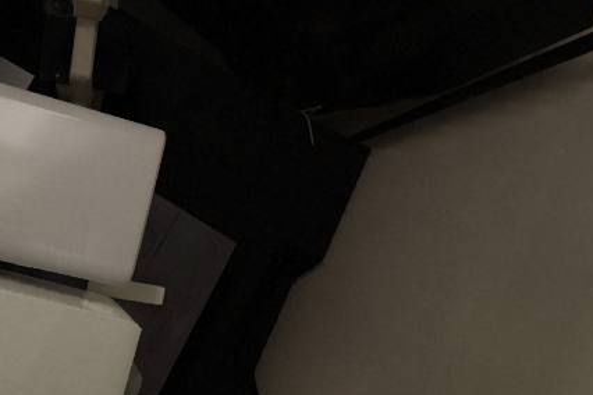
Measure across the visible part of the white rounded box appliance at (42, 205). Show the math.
Actual span ≈ 25.3 cm
Endpoints: (28, 266), (68, 103)
Span in the image = √((68 − 28)² + (266 − 103)²) = 168 px
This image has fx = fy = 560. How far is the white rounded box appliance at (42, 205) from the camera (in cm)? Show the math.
Distance from the camera = focal length × actual span / span in the image = 560 × 25.3 / 168 = 84.3 cm
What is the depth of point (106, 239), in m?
0.845
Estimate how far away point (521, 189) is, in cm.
93.7
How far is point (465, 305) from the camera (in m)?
0.929
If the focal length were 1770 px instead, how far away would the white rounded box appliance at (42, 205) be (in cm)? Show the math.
Distance from the camera = focal length × actual span / span in the image = 1770 × 25.3 / 168 = 266.6 cm
